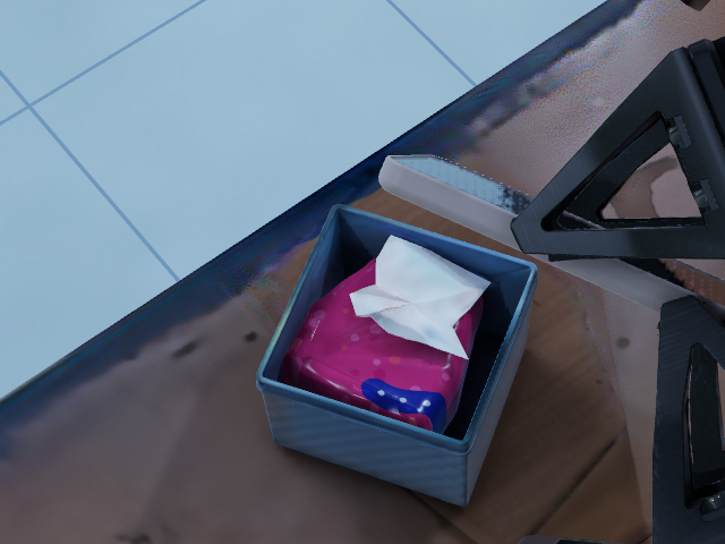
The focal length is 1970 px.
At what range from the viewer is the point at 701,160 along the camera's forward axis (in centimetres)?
59.5

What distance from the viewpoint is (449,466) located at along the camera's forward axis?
40.99 inches

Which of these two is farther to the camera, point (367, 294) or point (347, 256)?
point (347, 256)

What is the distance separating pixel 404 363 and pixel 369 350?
20mm

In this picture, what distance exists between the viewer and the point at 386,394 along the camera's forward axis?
105.0 centimetres

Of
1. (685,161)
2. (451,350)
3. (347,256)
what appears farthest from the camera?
(347,256)

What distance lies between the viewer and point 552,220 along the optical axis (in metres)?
0.63

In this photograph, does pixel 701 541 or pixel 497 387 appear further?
pixel 497 387

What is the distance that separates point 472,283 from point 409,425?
0.10m

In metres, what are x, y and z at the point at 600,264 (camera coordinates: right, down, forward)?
(0.076, -0.002, 0.630)

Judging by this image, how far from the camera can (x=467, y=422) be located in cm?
110.7

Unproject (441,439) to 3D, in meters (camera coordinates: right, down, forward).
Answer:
(0.040, 0.086, 1.014)

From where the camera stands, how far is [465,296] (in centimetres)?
107.7

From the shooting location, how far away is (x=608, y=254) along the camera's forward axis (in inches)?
24.41

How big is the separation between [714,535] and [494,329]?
0.53 metres

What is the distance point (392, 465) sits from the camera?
106.9 cm

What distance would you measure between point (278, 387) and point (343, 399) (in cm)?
4.1
